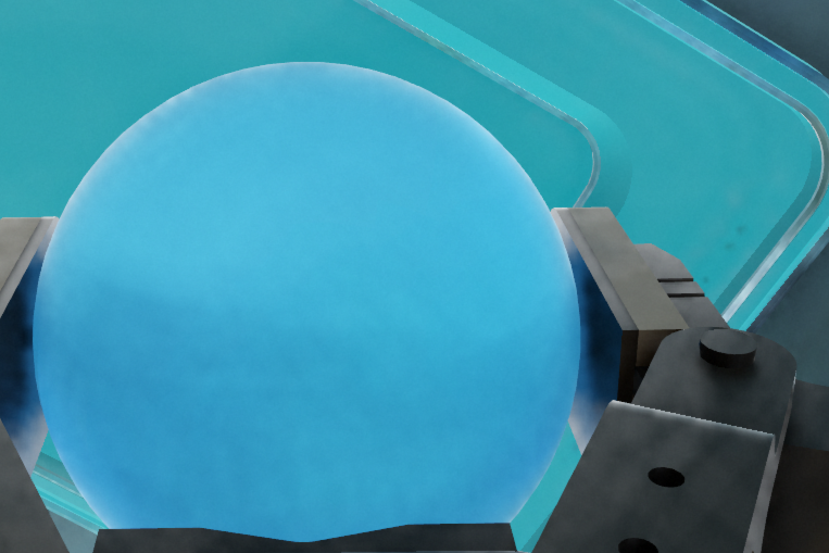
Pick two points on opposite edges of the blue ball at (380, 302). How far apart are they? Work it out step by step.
Real span ~ 5.7 cm
Endpoints: (36, 302), (577, 302)
Apparent span = 577 - 36 = 541 px
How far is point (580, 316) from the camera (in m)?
0.137
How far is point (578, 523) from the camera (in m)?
0.080
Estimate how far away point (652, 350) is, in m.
0.120
